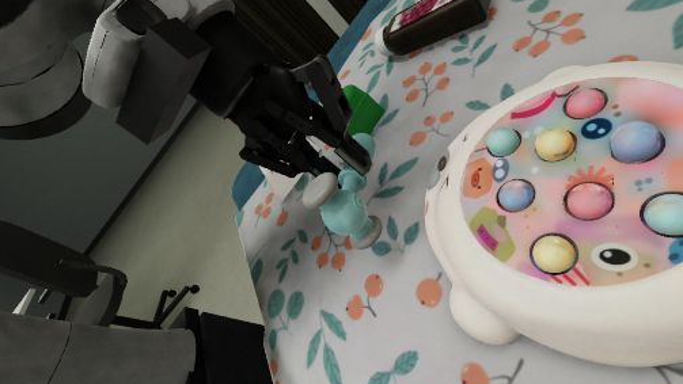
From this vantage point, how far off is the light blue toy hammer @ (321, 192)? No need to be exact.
Approximately 26 cm
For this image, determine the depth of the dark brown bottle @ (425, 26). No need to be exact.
Approximately 41 cm
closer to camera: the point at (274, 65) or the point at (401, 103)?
The point at (274, 65)
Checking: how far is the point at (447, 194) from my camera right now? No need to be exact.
Approximately 25 cm
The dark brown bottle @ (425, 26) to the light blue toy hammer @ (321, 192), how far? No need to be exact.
Approximately 30 cm
